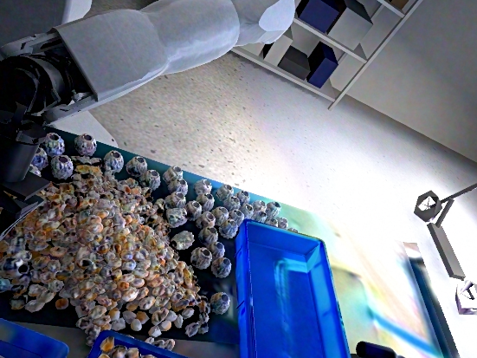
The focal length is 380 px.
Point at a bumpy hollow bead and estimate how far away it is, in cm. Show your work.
Pixel: (87, 145)
Endpoints: (80, 135), (91, 155)
Apparent size = √((91 − 80)² + (155 − 135)²) = 23 px
Actual size ≈ 4.6 cm
Depth = focal length × actual size ÷ apparent size = 380 × 4.6 ÷ 23 = 76.0 cm
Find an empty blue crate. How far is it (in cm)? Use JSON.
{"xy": [292, 329], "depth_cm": 81.3}
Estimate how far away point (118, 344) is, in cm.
56.8
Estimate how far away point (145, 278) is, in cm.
65.2
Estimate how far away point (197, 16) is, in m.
0.56
